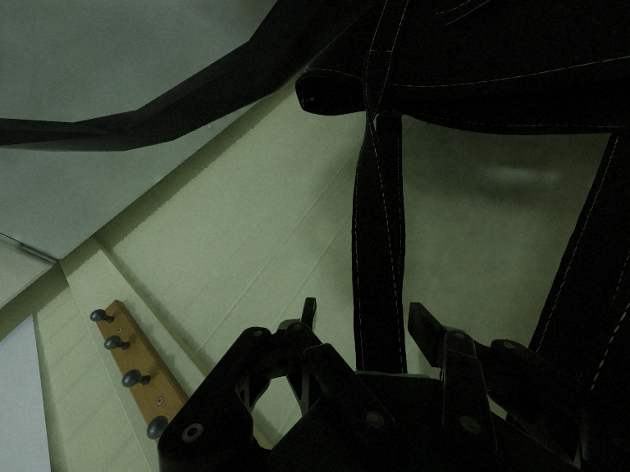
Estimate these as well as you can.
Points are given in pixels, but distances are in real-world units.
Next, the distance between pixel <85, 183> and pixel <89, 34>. 29.5 cm
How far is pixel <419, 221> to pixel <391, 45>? 22.1 cm
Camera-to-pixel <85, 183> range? 50.7 cm
